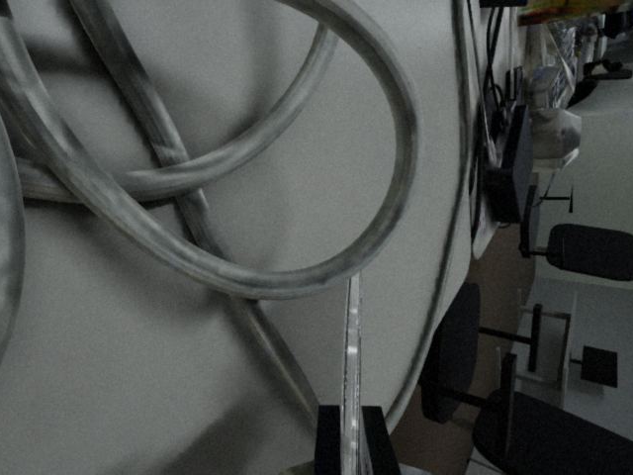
(1) How much distance separates the camera from the surface at 118,415? [metres] A rough figure will do.
Solution: 0.11 metres
(2) Report the point-to-point distance between the surface at 118,415 and the surface at 140,138. [metres] A rough figure will do.
Solution: 0.09 metres
(3) Which is further into the scene, the surface at 140,138 or the surface at 38,172?
Solution: the surface at 140,138
(4) When you look at this photo, can you tell me which of the two, the surface at 503,74 or the surface at 89,88, is positioned farther away from the camera that took it?
Solution: the surface at 503,74
(5) Measure the straight-line distance from the surface at 89,88 to the surface at 254,90. [metres] A rough figure will do.
Solution: 0.06 metres
